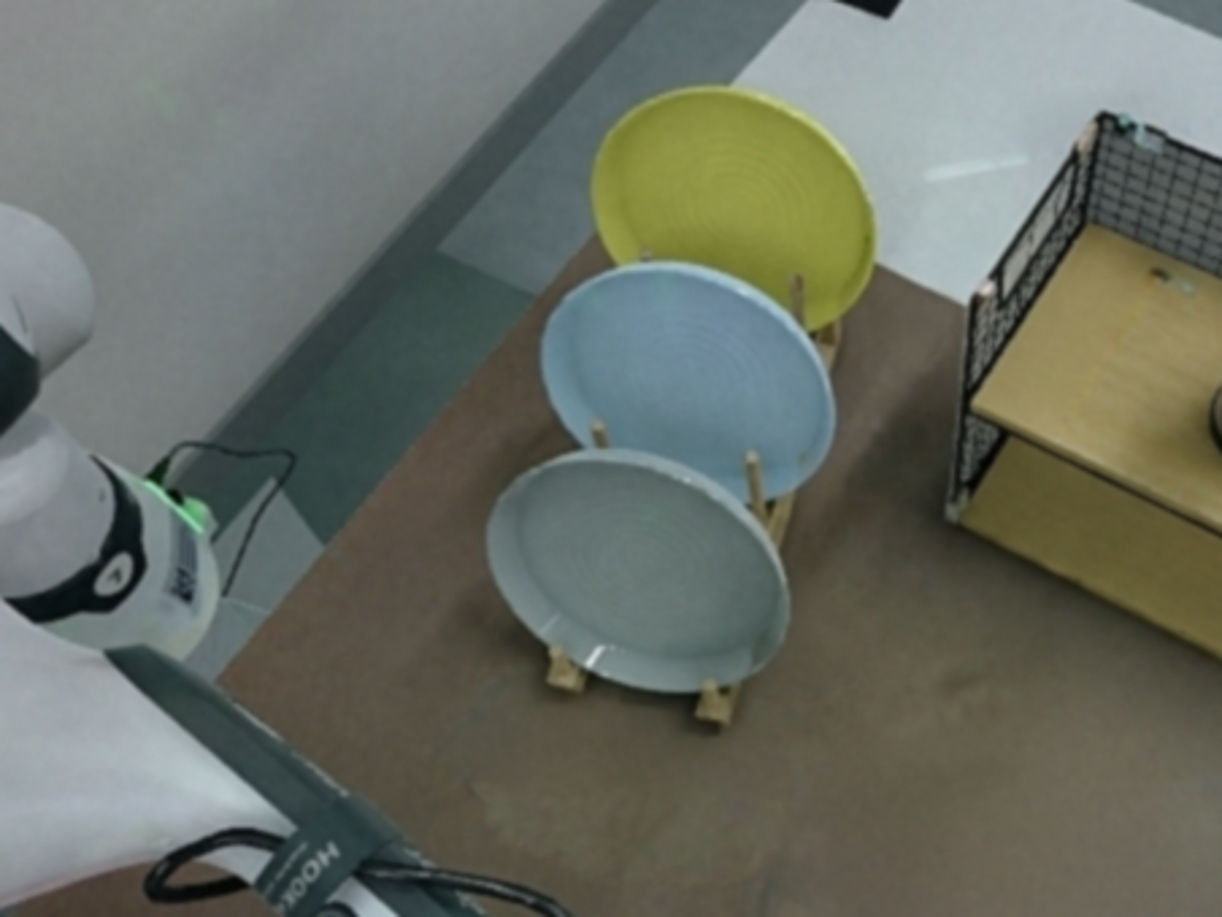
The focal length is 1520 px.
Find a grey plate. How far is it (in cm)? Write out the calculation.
Pixel: (593, 536)
Edge pixels: (497, 498), (782, 640)
Size in the image = √((782 - 497)² + (640 - 498)²) = 318 px
Actual size ≈ 18.6 cm
Distance = focal length · actual size / size in the image = 1520 · 18.6 / 318 = 88.9 cm
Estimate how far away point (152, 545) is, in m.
1.076
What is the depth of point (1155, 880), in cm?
89.7
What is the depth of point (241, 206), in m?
1.744
